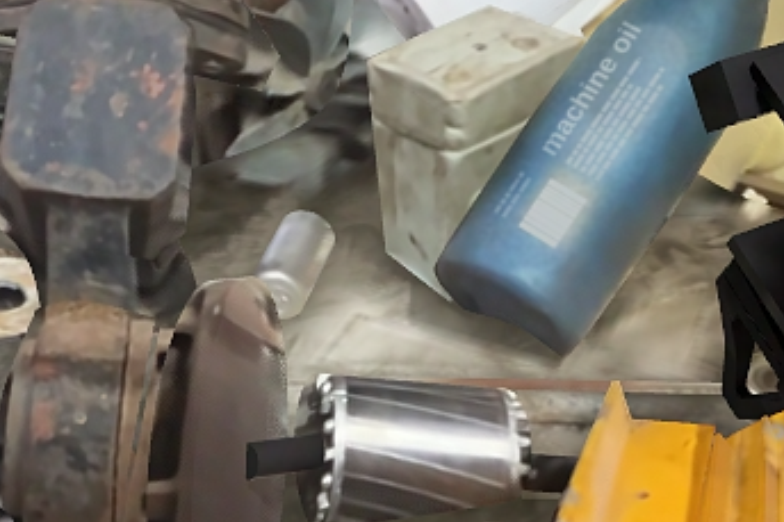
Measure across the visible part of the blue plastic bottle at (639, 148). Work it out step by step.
True size ≈ 8.0 cm
Opposite edges: (551, 89), (690, 182)
Apparent size = sqrt((690 - 551)^2 + (182 - 89)^2) = 167 px
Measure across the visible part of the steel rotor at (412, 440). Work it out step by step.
True size ≈ 5.1 cm
Opposite edges: (412, 381), (412, 517)
Apparent size = 517 - 381 = 136 px
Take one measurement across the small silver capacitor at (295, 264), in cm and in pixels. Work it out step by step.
True size ≈ 2.9 cm
Opposite edges: (266, 250), (318, 276)
Apparent size = sqrt((318 - 266)^2 + (276 - 250)^2) = 58 px
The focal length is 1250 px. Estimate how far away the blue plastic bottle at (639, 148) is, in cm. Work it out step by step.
Distance = focal length * true size / apparent size = 1250 * 8.0 / 167 = 59.9 cm
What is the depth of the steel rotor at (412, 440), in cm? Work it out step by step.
Distance = focal length * true size / apparent size = 1250 * 5.1 / 136 = 46.9 cm
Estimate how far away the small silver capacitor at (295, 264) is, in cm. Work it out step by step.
Distance = focal length * true size / apparent size = 1250 * 2.9 / 58 = 62.5 cm
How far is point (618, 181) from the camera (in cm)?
56.8
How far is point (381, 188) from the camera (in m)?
0.640
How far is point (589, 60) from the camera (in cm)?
59.8
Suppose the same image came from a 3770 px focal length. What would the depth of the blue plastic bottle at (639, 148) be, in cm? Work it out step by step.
Distance = focal length * true size / apparent size = 3770 * 8.0 / 167 = 180.6 cm
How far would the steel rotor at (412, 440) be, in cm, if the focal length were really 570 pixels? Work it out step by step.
Distance = focal length * true size / apparent size = 570 * 5.1 / 136 = 21.4 cm
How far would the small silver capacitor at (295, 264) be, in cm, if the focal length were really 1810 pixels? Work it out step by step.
Distance = focal length * true size / apparent size = 1810 * 2.9 / 58 = 90.5 cm
